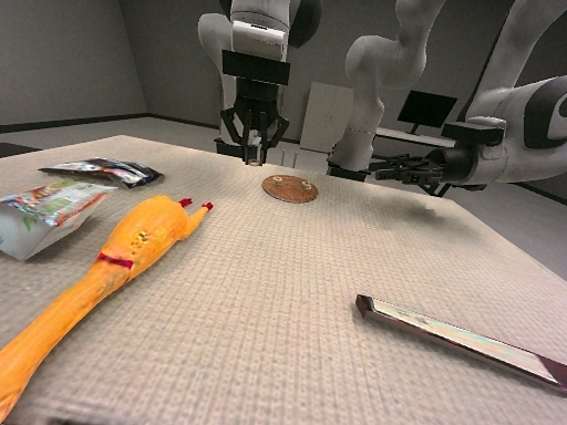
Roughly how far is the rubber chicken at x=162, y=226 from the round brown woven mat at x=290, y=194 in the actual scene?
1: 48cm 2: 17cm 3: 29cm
3
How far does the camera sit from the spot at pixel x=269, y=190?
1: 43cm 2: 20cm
1
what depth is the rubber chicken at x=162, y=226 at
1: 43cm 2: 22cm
2
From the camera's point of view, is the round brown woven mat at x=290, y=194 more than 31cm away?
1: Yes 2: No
1
